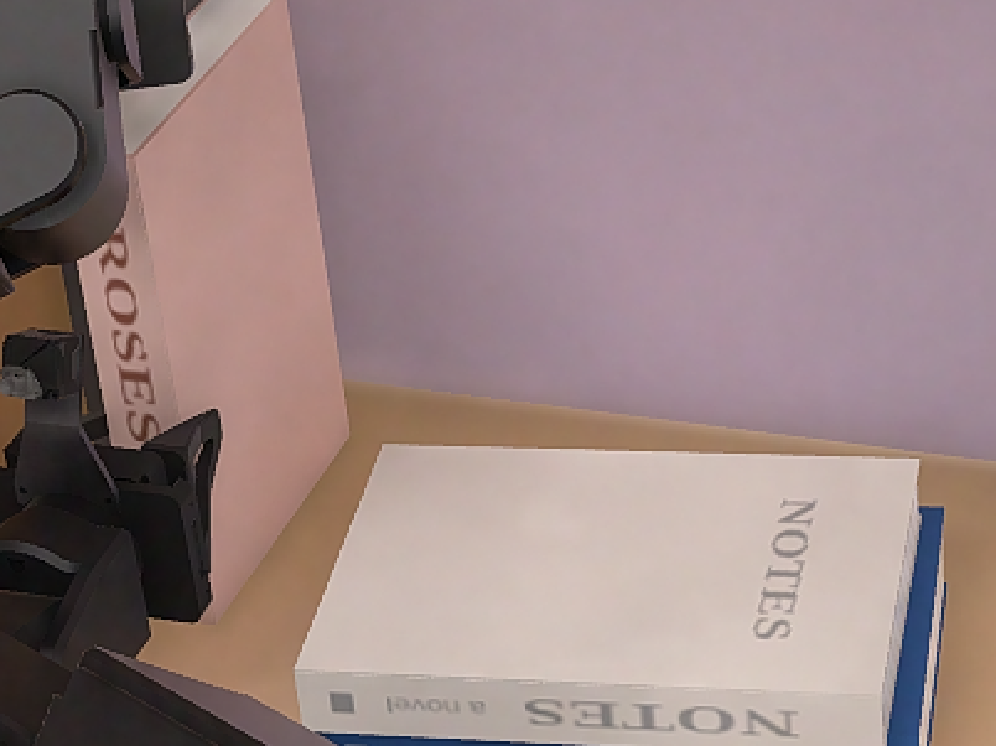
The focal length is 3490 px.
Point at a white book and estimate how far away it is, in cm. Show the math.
Position in the image: (799, 556)
Edge pixels: (329, 581), (906, 609)
Apparent size = √((906 - 329)² + (609 - 581)²) = 578 px
True size ≈ 23.6 cm
Depth = focal length · true size / apparent size = 3490 · 23.6 / 578 = 142.5 cm
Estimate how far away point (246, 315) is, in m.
1.550
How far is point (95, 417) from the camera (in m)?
1.506
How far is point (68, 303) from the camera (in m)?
1.541
